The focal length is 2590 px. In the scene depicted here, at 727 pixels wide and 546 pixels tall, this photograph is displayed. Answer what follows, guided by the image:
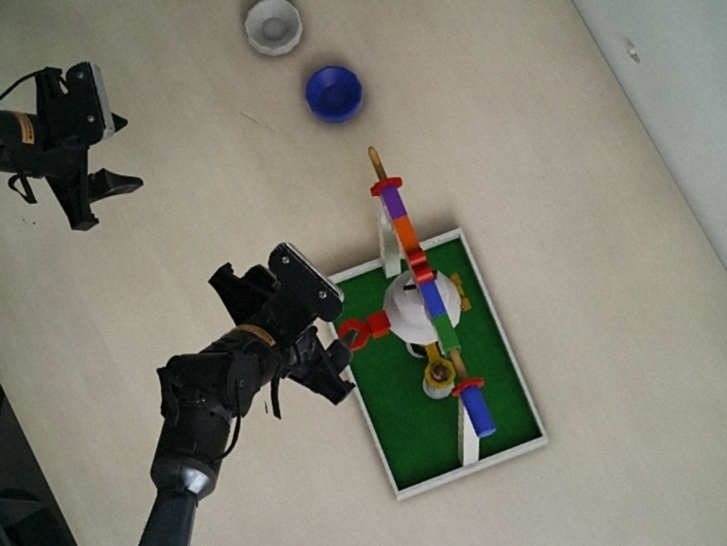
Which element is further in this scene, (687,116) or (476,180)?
(476,180)

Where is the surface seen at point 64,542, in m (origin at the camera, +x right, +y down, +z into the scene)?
(-0.375, 0.338, 3.258)

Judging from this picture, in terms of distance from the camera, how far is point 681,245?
2.658 metres

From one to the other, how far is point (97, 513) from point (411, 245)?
0.471 metres

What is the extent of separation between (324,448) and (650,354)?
1.129 ft

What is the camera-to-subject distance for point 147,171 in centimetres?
270.1

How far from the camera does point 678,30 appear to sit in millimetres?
2402

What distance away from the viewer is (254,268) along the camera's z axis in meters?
2.376

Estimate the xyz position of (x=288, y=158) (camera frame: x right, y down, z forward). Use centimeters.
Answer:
(-7.8, -11.9, 270.0)

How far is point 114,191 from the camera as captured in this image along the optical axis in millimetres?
2532

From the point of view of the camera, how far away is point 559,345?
263.2 centimetres

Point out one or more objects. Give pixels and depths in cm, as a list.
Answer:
- heart [417, 263]: 235.5 cm
- yellow linked rings [433, 361]: 257.7 cm
- white dish [277, 21]: 274.0 cm
- blue dish [336, 98]: 271.2 cm
- blue cylinder [482, 417]: 231.3 cm

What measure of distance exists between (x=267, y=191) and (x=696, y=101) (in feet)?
1.581

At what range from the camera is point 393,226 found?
2382 mm

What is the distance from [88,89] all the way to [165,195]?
0.292 metres

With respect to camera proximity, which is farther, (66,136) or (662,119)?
(662,119)

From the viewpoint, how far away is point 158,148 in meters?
2.708
